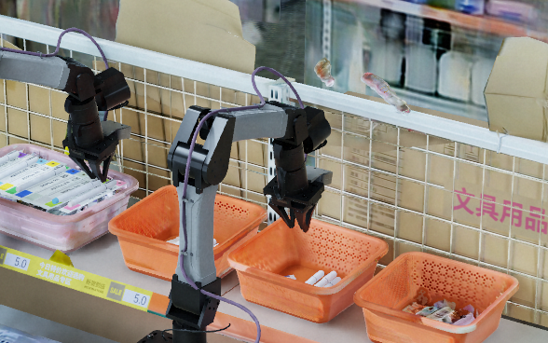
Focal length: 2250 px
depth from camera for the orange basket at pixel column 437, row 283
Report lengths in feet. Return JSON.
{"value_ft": 14.3}
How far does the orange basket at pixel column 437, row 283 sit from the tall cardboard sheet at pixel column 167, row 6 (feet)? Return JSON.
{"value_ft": 2.6}
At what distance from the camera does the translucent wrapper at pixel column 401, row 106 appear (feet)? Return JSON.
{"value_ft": 14.1}
